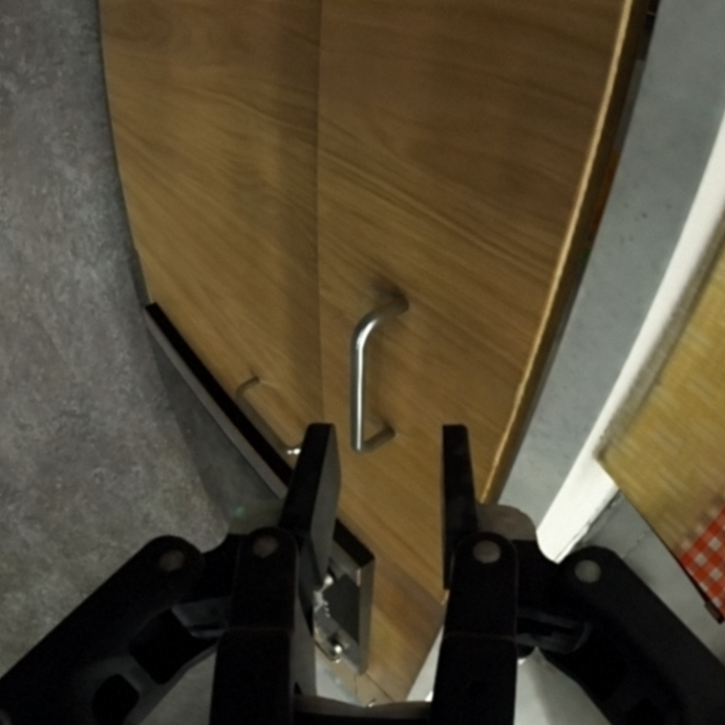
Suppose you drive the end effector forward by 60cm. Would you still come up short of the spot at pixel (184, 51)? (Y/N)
N
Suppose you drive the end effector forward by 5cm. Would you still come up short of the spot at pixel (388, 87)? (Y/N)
Y
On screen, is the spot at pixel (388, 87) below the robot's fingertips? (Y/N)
N
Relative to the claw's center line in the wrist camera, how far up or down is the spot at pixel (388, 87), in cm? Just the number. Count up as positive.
9.0
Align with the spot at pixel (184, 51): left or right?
left
